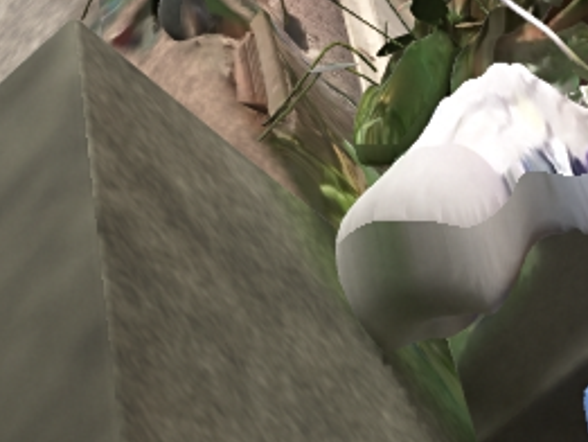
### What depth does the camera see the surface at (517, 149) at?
2.86 m.

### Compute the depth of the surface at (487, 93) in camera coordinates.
2.92 m.

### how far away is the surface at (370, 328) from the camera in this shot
2.95 m.

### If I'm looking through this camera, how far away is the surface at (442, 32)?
3.17 m.

